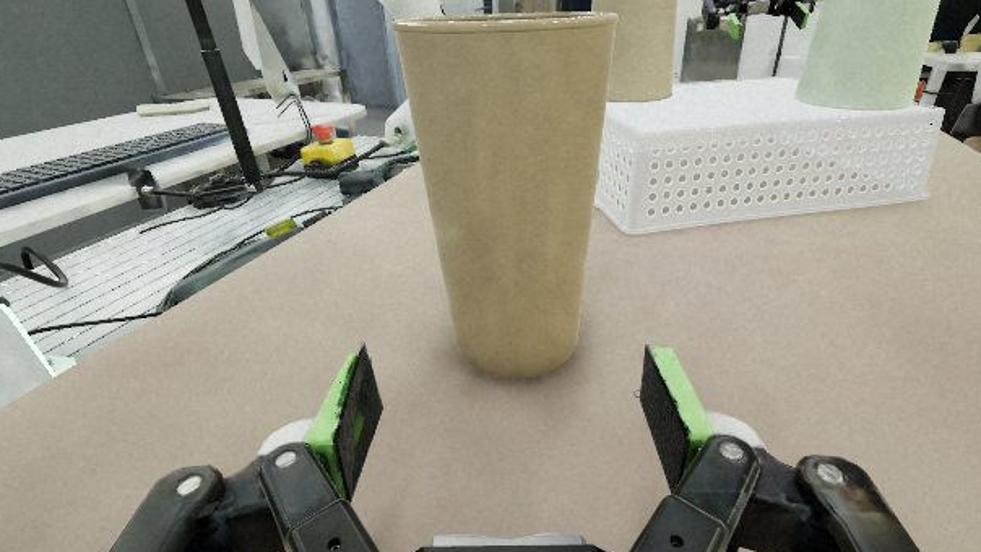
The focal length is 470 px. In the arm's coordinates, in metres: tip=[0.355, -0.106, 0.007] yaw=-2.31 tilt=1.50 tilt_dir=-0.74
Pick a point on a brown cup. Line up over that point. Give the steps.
Brown cup: at (504, 255)
Where the gripper would land: (515, 465)
Offset right in the image ≈ -0.002 m
Offset up in the image ≈ 0.043 m
Image right, in the arm's axes = (cos(yaw), sin(yaw)) = (cos(-2.31), sin(-2.31)) = (-0.674, -0.739)
Image up, in the arm's axes = (-sin(yaw), cos(yaw)) = (0.739, -0.674)
Move = offset right × image right + offset up × image up = -0.002 × (-0.674, -0.739) + 0.043 × (0.739, -0.674) = (0.033, -0.028) m
Goal = tip + move = (0.355, -0.106) + (0.033, -0.028) = (0.388, -0.134) m
Distance to move = √(0.033² + (-0.028)²) = 0.043 m
Lined up before the move (within 0.02 m)? 0.043 ≥ 0.02, so no
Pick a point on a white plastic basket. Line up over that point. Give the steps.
White plastic basket: at (705, 124)
Where the gripper would land: (515, 465)
Offset right in the image ≈ 0.150 m
Offset up in the image ≈ 0.241 m
Image right, in the arm's axes = (cos(yaw), sin(yaw)) = (cos(-2.31), sin(-2.31)) = (-0.674, -0.739)
Image up, in the arm's axes = (-sin(yaw), cos(yaw)) = (0.739, -0.674)
Move = offset right × image right + offset up × image up = 0.150 × (-0.674, -0.739) + 0.241 × (0.739, -0.674) = (0.077, -0.273) m
Goal = tip + move = (0.355, -0.106) + (0.077, -0.273) = (0.432, -0.379) m
Distance to move = √(0.077² + (-0.273)²) = 0.284 m
Lined up before the move (within 0.02 m)? 0.284 ≥ 0.02, so no
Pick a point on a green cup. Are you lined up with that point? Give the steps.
Green cup: at (869, 23)
Where the gripper would land: (515, 465)
Offset right in the image ≈ 0.274 m
Offset up in the image ≈ 0.270 m
Image right, in the arm's axes = (cos(yaw), sin(yaw)) = (cos(-2.31), sin(-2.31)) = (-0.674, -0.739)
Image up, in the arm's axes = (-sin(yaw), cos(yaw)) = (0.739, -0.674)
Move = offset right × image right + offset up × image up = 0.274 × (-0.674, -0.739) + 0.270 × (0.739, -0.674) = (0.015, -0.384) m
Goal = tip + move = (0.355, -0.106) + (0.015, -0.384) = (0.370, -0.490) m
Distance to move = √(0.015² + (-0.384)²) = 0.384 m
Lined up (within 0.02 m)? 0.384 ≥ 0.02, so no
